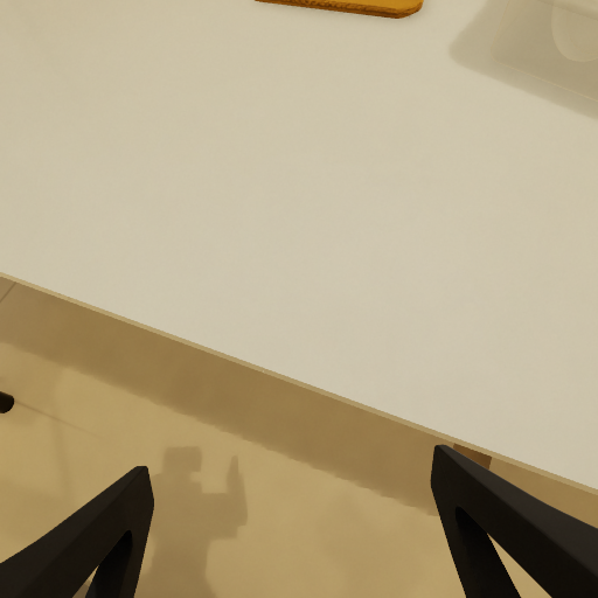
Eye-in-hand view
Q1. In this picture, how far from the camera is the spot at (144, 498) (millimeters)? Digits only.
A1. 99

Q2. Estimate depth: the spot at (494, 509). (Unit: millimeters) Digits only.
A2. 74

Q3. How far into the scene is the spot at (108, 536), counting from the camera (millimeters)? Digits only.
A3. 79

